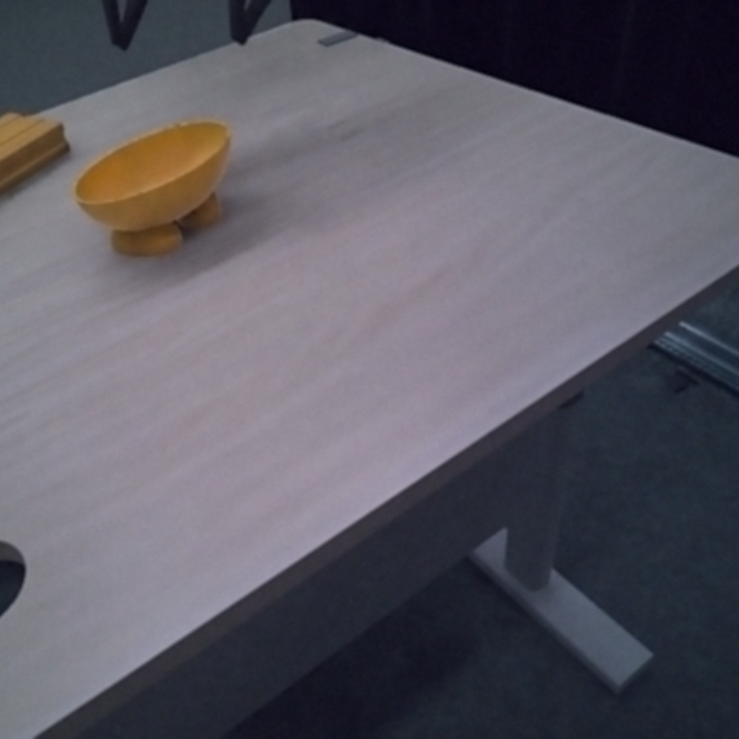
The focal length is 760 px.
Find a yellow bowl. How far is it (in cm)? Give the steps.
Pixel: (137, 170)
Edges: (97, 223), (229, 157)
Span in pixels = √((229 − 97)² + (223 − 157)²) = 148 px
Actual span ≈ 10.3 cm
Depth = focal length × actual span ÷ span in pixels = 760 × 10.3 ÷ 148 = 52.9 cm
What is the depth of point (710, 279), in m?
0.434
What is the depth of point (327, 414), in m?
0.392
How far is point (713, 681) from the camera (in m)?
0.869
